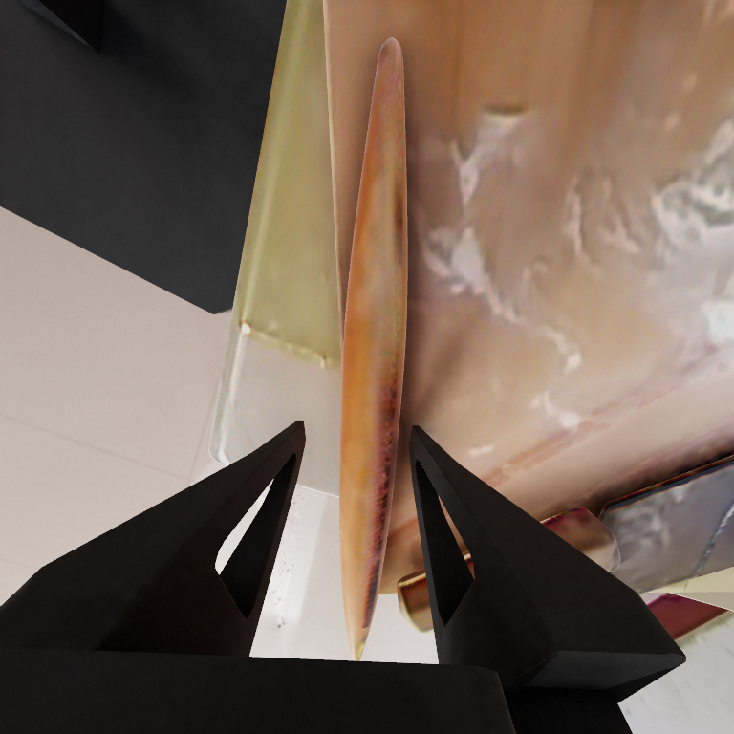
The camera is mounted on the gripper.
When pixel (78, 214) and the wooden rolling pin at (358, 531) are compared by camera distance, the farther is pixel (78, 214).
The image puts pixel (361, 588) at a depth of 118 mm.
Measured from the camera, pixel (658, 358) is 102 mm away.
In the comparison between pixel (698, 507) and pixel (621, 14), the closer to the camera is pixel (621, 14).
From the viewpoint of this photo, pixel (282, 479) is 91 mm away.
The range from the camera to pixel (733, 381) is 106 mm.
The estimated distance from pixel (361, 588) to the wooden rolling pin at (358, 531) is 44 mm.
